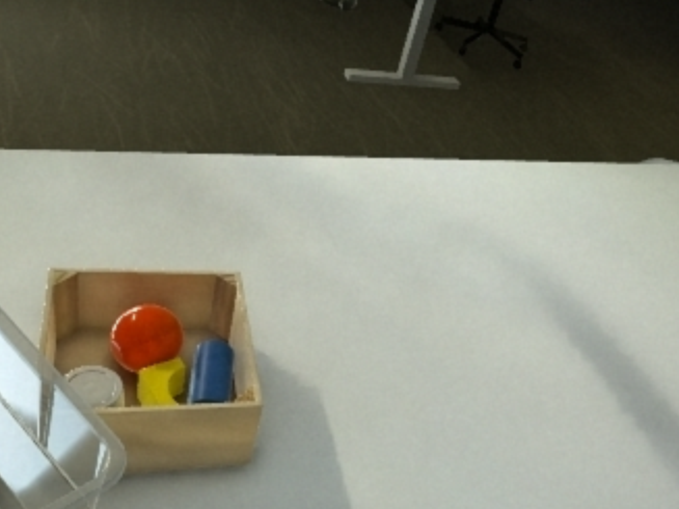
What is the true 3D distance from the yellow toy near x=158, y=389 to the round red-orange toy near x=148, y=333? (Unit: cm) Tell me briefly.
They're about 4.0 cm apart.
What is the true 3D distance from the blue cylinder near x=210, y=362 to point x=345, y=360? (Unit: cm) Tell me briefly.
They're about 12.3 cm apart.
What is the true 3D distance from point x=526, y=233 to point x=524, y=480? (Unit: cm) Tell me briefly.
They're about 35.1 cm apart.
